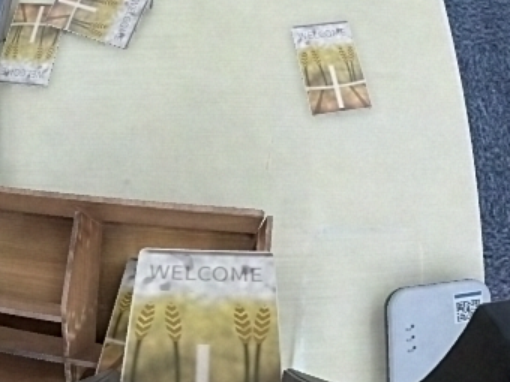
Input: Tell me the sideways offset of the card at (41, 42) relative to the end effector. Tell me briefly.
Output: Estimate: 5.5 in left.
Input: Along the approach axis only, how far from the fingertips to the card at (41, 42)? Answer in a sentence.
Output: That'd be 12.7 in.
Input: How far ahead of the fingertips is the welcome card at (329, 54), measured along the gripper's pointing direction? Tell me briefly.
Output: 11.9 in or so.
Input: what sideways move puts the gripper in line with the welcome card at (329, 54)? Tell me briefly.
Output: From here, 4.5 in right.
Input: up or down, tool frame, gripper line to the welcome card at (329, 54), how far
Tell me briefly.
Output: Target offset 1.4 in up.
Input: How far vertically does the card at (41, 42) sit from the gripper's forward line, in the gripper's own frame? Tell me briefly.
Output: 1.7 in up in the tool frame.
